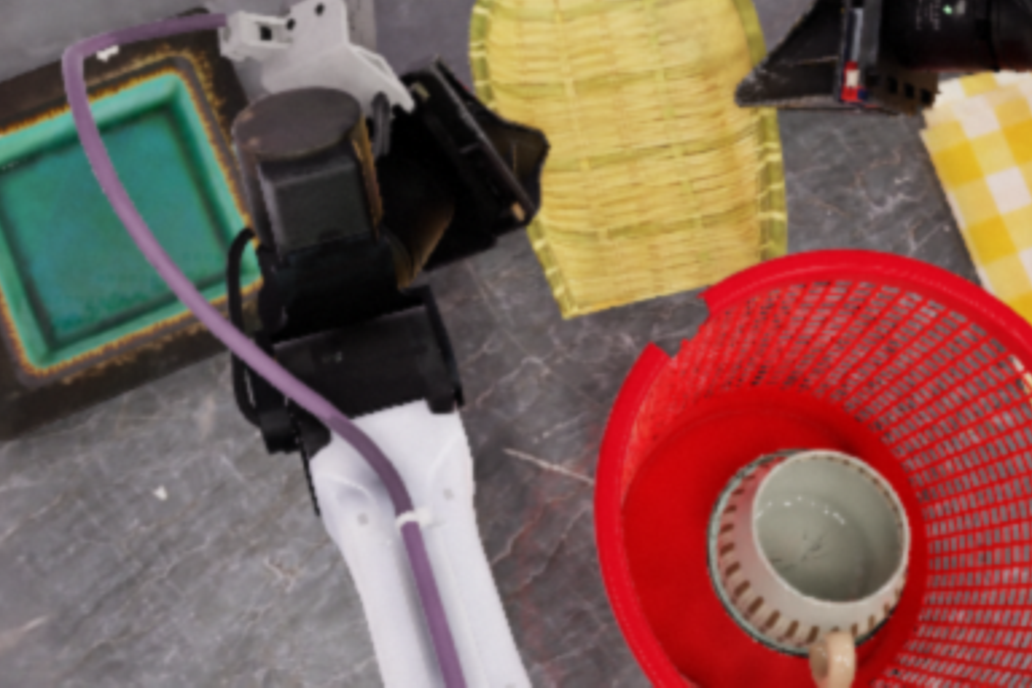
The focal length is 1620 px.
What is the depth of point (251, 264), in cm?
96.8
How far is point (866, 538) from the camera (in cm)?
91.9
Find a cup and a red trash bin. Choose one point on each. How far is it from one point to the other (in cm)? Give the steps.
Cup: pixel (796, 528), depth ≈ 92.7 cm
Red trash bin: pixel (673, 592), depth ≈ 94.6 cm
Offset in the image plane ≈ 8.1 cm
Depth offset = 94.6 − 92.7 = 1.9 cm
Total distance = √(offset in the image plane² + depth offset²) = √(8.1² + 1.9²) = 8.3 cm
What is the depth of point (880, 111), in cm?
88.1
